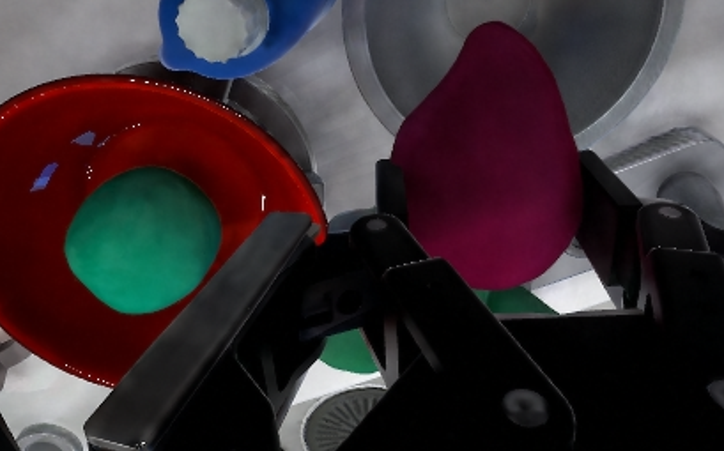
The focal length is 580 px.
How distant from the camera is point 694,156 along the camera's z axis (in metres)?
0.287

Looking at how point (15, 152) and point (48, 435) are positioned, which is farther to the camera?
point (48, 435)

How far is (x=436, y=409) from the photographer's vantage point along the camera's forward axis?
3.19 inches

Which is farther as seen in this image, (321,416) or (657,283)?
(321,416)

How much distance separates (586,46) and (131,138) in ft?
0.811

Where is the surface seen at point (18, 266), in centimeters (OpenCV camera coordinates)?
(-15.8, 1.8, 27.1)

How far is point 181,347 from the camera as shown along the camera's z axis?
0.283 feet

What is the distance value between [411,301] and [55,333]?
9.64 inches

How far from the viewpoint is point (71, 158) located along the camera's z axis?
0.270m

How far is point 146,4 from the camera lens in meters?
0.269

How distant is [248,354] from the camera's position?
3.81 inches

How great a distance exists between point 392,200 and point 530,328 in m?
0.052

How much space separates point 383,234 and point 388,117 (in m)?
0.186

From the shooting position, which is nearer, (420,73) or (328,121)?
(328,121)

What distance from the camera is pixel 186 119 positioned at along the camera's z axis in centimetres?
26.6

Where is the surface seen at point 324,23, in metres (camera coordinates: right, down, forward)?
(-0.018, -0.098, 0.273)

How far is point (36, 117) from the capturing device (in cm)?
23.2

